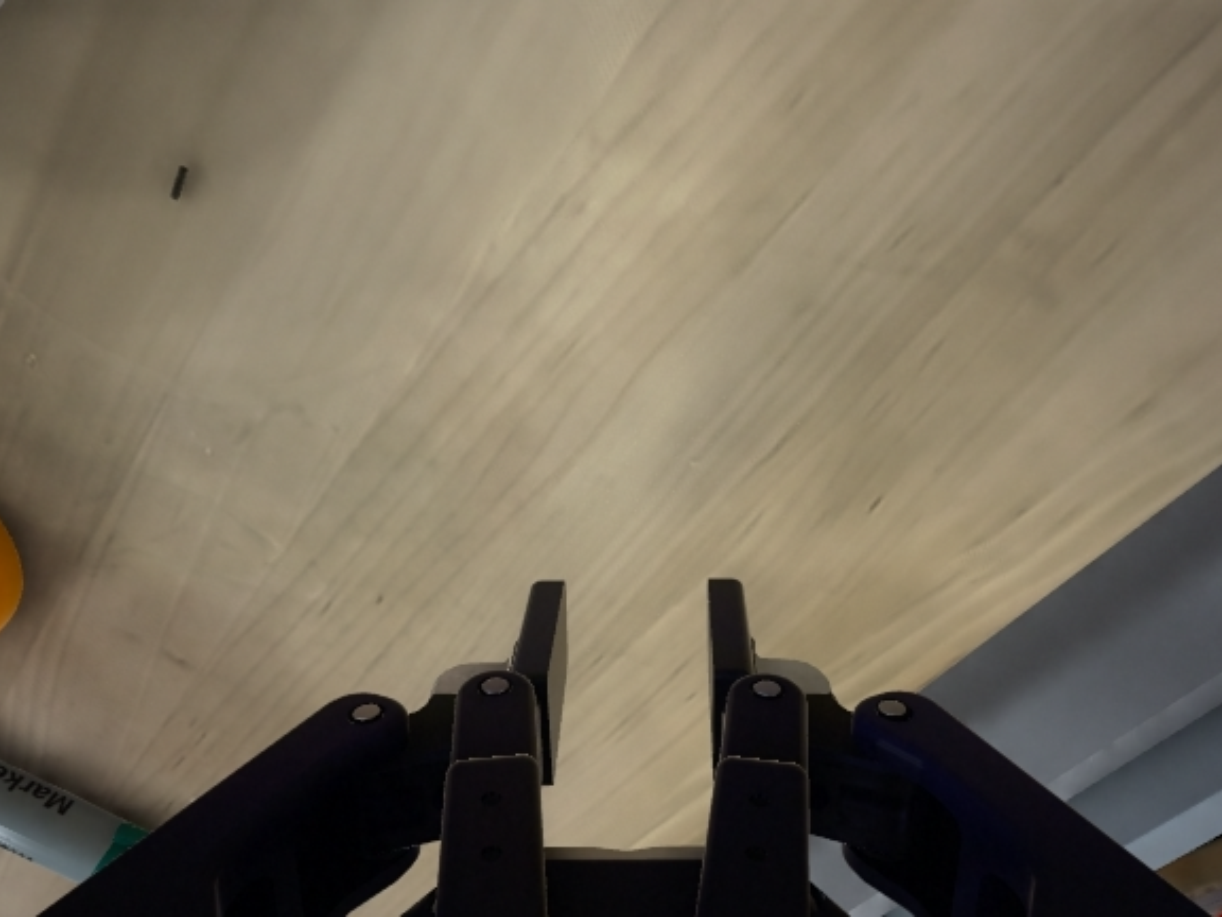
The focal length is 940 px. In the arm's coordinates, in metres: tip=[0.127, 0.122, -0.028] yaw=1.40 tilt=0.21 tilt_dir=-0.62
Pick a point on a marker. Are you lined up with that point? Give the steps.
Marker: at (56, 833)
Going straight down, the gripper lands at: (654, 517)
Gap right in the picture ≈ -0.179 m
Gap up in the picture ≈ -0.112 m
Picture right, in the arm's axes = (cos(yaw), sin(yaw)) = (cos(1.40), sin(1.40)) = (0.170, 0.985)
Picture up, in the arm's axes = (-sin(yaw), cos(yaw)) = (-0.985, 0.170)
Move = gap right · picture right + gap up · picture up = -0.179 · (0.170, 0.985) + (-0.112) · (-0.985, 0.170) = (0.080, -0.195) m
Goal = tip + move = (0.127, 0.122) + (0.080, -0.195) = (0.207, -0.073) m
Distance to move = √(0.080² + (-0.195)²) = 0.211 m
Lined up (within 0.02 m)? 0.211 ≥ 0.02, so no
